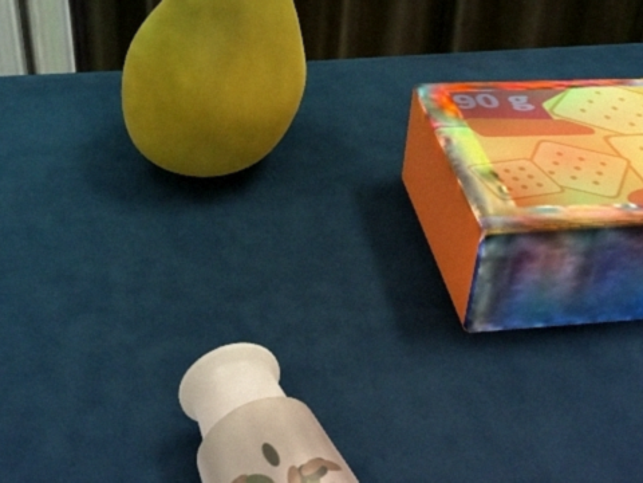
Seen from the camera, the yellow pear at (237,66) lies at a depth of 37 cm.
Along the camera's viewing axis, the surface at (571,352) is 33 cm out.
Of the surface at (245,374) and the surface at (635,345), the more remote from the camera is the surface at (635,345).
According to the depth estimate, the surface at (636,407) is 32 cm from the camera.
